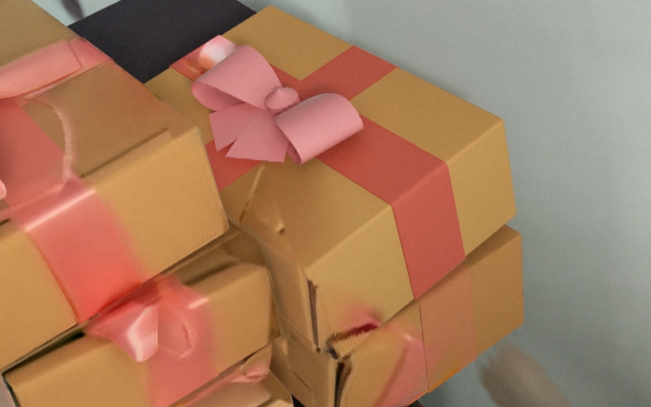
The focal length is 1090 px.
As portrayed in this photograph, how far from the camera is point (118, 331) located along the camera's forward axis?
319mm

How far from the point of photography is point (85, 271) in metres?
0.309

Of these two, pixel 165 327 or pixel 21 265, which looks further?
pixel 165 327

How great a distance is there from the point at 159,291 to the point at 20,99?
0.073m

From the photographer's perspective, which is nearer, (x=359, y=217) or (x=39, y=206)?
(x=39, y=206)

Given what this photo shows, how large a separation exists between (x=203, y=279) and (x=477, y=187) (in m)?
0.095

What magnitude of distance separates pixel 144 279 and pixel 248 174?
57mm

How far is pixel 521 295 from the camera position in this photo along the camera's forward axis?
1.345 ft

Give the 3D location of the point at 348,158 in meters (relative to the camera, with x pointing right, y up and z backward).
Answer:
(0.008, 0.015, -0.357)

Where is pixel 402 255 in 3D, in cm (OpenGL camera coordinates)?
(2.5, -1.7, -35.1)

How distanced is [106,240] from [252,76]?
9.9 cm

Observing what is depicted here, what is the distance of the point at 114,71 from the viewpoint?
0.342m

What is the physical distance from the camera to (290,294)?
349 mm

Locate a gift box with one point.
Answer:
[325, 112]

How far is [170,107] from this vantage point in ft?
1.054

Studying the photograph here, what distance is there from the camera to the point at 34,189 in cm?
30.0

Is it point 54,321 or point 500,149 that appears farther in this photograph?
point 500,149

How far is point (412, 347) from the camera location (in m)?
0.381
